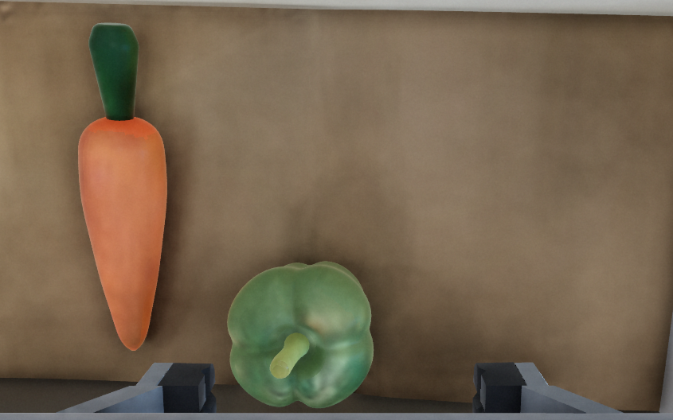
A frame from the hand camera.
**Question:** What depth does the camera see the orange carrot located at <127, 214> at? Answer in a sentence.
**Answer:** The camera sees the orange carrot located at <127, 214> at a depth of 24.0 cm.

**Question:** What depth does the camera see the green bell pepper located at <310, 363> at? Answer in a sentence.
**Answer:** The camera sees the green bell pepper located at <310, 363> at a depth of 22.0 cm.

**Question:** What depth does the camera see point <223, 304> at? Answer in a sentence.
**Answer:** The camera sees point <223, 304> at a depth of 27.6 cm.

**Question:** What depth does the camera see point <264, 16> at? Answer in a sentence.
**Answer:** The camera sees point <264, 16> at a depth of 25.3 cm.

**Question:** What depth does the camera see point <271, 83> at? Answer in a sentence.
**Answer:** The camera sees point <271, 83> at a depth of 25.8 cm.

